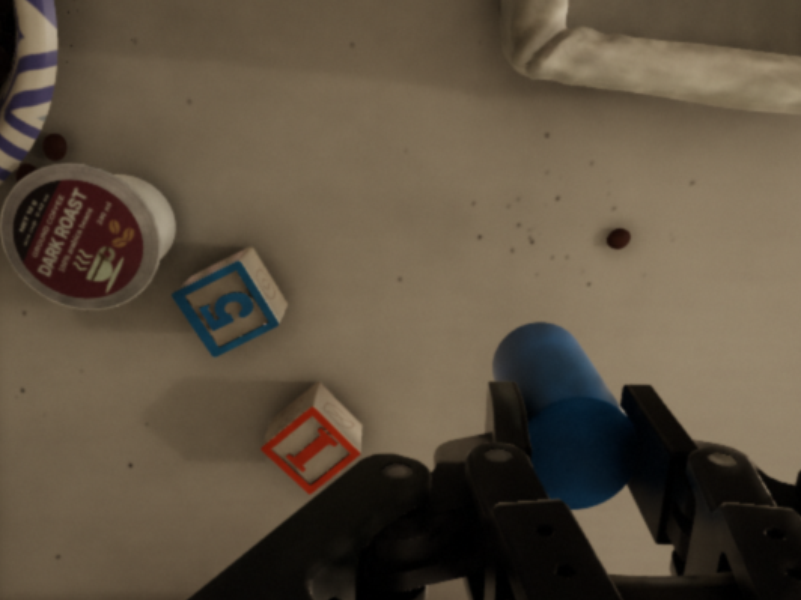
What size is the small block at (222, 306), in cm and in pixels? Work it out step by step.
Real span: about 3.8 cm
Edges: (189, 323), (273, 281)
Apparent span = sqrt((273 - 189)^2 + (323 - 281)^2) = 94 px
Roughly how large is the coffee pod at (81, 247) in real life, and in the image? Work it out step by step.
Real span: about 5.0 cm
Edges: (67, 306), (101, 170)
Apparent span = sqrt((101 - 67)^2 + (306 - 170)^2) = 140 px
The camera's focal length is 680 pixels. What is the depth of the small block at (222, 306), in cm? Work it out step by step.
Distance = focal length * real span / apparent span = 680 * 3.8 / 94 = 27.5 cm
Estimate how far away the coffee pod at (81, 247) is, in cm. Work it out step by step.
Distance = focal length * real span / apparent span = 680 * 5.0 / 140 = 24.3 cm
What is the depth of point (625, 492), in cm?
34.5
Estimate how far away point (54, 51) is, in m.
0.215
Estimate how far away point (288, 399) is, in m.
0.306
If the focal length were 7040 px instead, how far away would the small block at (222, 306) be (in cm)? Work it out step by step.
Distance = focal length * real span / apparent span = 7040 * 3.8 / 94 = 284.6 cm
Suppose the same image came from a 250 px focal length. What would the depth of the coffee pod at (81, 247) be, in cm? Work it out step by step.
Distance = focal length * real span / apparent span = 250 * 5.0 / 140 = 8.9 cm
